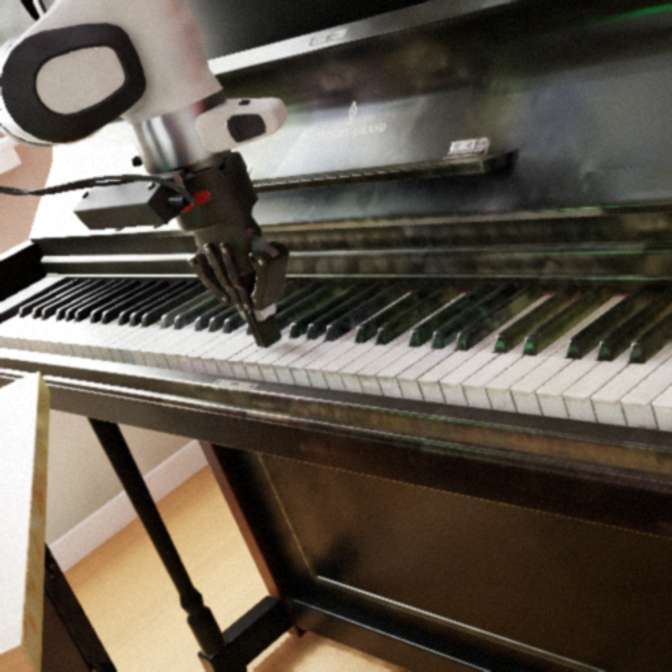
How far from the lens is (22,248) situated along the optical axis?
165.3 cm

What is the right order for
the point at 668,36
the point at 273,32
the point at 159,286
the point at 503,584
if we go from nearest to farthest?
the point at 668,36 → the point at 273,32 → the point at 159,286 → the point at 503,584

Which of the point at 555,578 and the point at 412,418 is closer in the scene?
the point at 412,418

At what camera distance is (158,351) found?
119.0 cm

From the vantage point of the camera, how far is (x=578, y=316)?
0.878 meters

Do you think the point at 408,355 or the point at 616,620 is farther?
the point at 616,620

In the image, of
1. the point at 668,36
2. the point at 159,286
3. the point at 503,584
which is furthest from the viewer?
the point at 503,584

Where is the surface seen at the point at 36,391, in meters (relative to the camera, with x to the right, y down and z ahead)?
(-0.322, 0.060, 1.252)

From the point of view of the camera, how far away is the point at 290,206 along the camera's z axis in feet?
3.862

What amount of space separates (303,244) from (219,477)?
2.618ft

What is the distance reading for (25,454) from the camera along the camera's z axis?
108.7cm

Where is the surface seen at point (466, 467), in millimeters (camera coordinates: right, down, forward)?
(95, 96, 844)

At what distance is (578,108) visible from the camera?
0.915 metres

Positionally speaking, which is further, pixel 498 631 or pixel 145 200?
pixel 498 631

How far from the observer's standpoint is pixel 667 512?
0.714 meters

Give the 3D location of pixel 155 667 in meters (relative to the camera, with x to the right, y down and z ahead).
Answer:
(-0.323, 0.593, 2.083)

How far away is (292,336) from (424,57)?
0.282 m

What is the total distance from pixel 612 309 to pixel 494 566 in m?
0.726

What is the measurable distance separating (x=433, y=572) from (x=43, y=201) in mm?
758

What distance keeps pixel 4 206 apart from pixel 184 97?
1.592 metres

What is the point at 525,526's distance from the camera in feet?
4.623

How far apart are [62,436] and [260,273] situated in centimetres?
165.8

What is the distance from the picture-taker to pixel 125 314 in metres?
1.335
